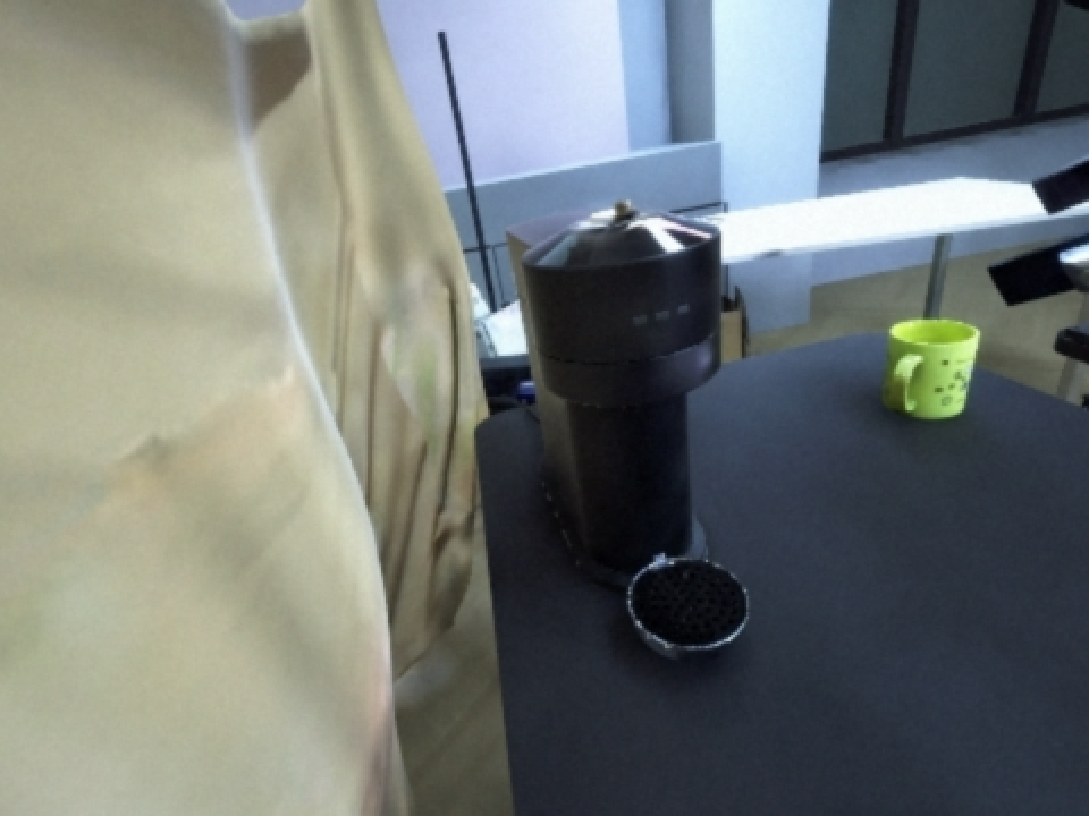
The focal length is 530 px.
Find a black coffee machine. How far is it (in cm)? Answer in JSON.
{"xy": [640, 323], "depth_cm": 32.6}
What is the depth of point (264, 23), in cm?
47.6
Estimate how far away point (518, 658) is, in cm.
42.9
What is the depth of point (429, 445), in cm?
101.0
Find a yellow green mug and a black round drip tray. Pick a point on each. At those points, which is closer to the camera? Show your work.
Yellow green mug: at (931, 379), depth ≈ 61.1 cm
Black round drip tray: at (704, 604), depth ≈ 40.5 cm
Comparison: 40.5 < 61.1
Closer to the camera: black round drip tray
